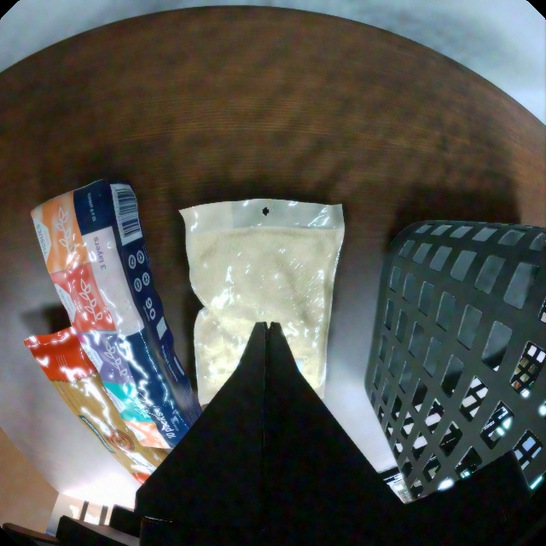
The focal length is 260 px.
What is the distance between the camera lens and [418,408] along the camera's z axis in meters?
0.344

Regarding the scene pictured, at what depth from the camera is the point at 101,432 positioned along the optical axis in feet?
0.735

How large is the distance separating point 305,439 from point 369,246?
229 mm

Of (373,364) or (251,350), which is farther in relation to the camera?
(373,364)

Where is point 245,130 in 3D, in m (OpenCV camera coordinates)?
(-0.023, -0.120, 0.194)

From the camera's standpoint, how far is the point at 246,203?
191mm

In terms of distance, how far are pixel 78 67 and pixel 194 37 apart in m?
0.121

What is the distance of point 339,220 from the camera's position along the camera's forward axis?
0.706ft

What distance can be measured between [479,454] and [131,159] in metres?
0.319

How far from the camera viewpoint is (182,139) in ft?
0.614

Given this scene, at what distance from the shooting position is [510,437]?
0.209ft

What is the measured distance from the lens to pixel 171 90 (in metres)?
0.171

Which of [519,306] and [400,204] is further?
[519,306]

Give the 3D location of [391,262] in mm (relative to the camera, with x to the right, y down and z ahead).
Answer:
(101, -9, 204)

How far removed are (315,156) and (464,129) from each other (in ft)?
0.707

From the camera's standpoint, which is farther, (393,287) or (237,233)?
(393,287)

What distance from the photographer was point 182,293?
0.225 metres
